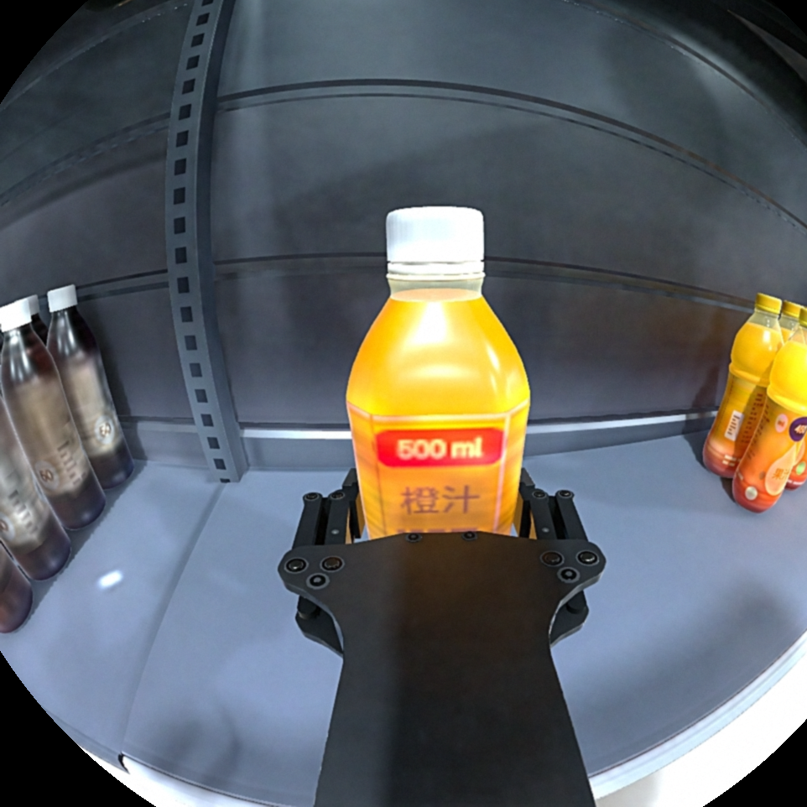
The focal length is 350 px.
Distance the end effector must still advance to draw level with the yellow capped orange juice bottle at column 768, row 467?
Answer: about 0.05 m
For alignment with the yellow capped orange juice bottle at column 768, row 467, is a left correction of the hand required? True or false?
Answer: false
